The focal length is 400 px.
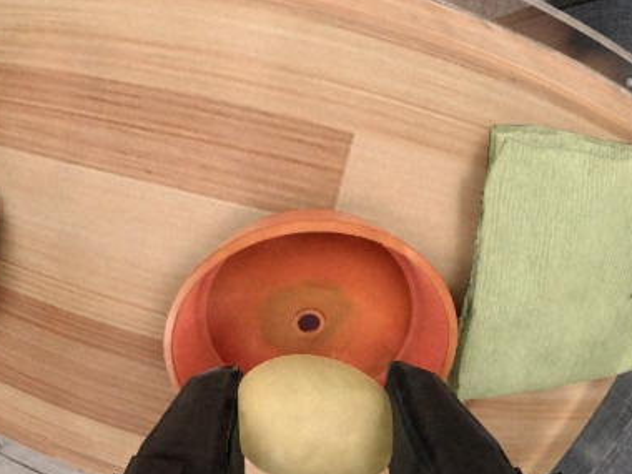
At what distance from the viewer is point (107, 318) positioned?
136mm

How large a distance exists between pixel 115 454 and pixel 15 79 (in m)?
0.17

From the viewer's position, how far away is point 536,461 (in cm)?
17.9

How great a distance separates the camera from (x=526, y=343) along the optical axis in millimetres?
131

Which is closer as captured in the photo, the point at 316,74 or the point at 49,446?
the point at 316,74

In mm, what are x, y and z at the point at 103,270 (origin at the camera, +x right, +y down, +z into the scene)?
(-75, 13, 130)

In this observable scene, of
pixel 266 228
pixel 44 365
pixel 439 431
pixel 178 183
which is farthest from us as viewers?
pixel 44 365

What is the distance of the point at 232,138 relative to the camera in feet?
0.39

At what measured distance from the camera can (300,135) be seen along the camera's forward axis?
11.8cm

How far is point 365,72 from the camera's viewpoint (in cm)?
11.3

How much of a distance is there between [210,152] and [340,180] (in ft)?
0.13

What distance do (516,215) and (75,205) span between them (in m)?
0.15

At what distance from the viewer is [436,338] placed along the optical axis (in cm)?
12.3

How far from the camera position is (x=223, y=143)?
0.12 m

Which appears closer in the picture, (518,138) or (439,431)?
(439,431)

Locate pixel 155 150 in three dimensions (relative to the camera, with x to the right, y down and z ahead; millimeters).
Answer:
(-50, -27, 117)

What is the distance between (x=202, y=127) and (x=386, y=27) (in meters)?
0.06
